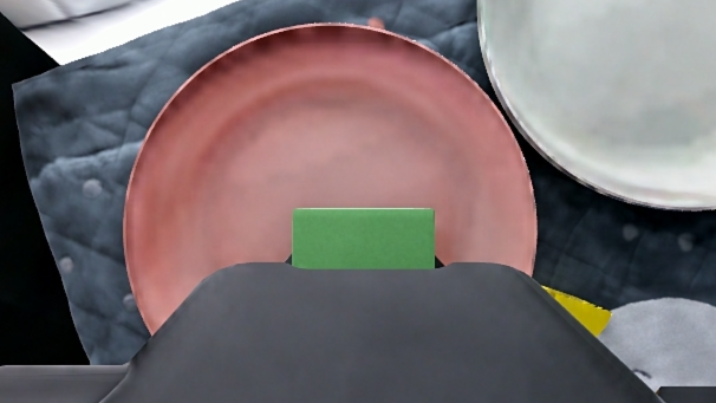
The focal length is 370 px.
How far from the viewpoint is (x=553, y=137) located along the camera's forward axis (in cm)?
19.6

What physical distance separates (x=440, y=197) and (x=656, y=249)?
12.4 cm

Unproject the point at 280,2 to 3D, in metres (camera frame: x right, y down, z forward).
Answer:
(-0.043, -0.111, 0.207)

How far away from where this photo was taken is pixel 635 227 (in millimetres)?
208

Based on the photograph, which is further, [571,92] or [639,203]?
[571,92]

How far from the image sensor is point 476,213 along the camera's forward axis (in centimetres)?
19.7

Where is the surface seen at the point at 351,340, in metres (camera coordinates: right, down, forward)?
(-0.001, 0.011, 0.030)

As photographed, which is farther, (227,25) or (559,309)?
(227,25)

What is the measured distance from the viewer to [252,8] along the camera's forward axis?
20.7 centimetres

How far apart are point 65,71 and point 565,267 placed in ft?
0.99

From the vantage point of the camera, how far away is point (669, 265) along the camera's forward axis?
0.21 meters

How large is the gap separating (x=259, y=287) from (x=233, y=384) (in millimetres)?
14

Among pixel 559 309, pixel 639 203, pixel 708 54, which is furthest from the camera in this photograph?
pixel 708 54

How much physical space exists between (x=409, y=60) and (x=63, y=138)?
0.642 ft

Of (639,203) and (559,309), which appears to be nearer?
(559,309)

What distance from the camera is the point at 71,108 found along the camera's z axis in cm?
20.7

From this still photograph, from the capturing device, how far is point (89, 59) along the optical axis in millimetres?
209

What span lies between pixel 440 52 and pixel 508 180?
8.1 centimetres

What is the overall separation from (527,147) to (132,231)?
8.28 inches

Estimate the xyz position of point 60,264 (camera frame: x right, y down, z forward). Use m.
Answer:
(-0.167, 0.035, 0.207)

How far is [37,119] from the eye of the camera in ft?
0.67

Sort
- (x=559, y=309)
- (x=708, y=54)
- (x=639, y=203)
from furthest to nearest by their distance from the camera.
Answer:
(x=708, y=54)
(x=639, y=203)
(x=559, y=309)

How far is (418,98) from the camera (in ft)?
0.64
